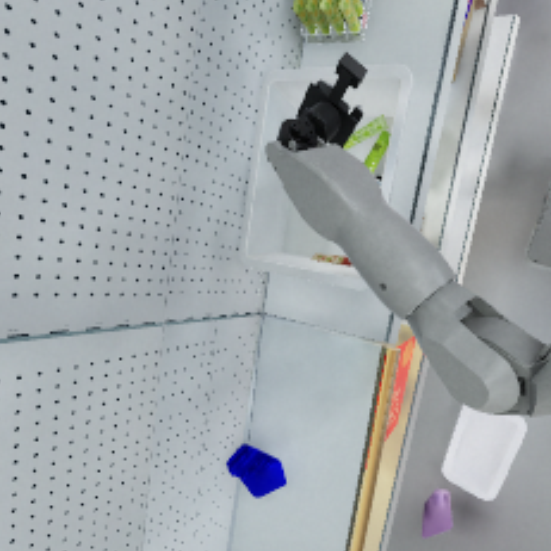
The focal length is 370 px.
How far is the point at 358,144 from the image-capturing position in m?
0.855

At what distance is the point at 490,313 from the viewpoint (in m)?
0.441

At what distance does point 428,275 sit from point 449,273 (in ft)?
0.114

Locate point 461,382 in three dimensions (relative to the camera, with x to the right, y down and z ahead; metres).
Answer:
(0.244, 0.137, 0.407)

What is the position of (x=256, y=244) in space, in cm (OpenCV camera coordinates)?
(-1.2, -5.9, 89.1)

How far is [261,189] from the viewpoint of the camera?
0.877 m

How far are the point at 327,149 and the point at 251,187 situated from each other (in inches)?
12.92

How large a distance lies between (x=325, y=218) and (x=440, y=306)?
204 millimetres

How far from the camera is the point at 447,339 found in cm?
41.3

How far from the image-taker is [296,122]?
0.579 meters

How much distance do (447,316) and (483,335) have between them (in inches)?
1.88

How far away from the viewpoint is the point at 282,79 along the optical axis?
835mm

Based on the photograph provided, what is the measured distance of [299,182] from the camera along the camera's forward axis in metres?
0.552

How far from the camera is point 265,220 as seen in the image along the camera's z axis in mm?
902
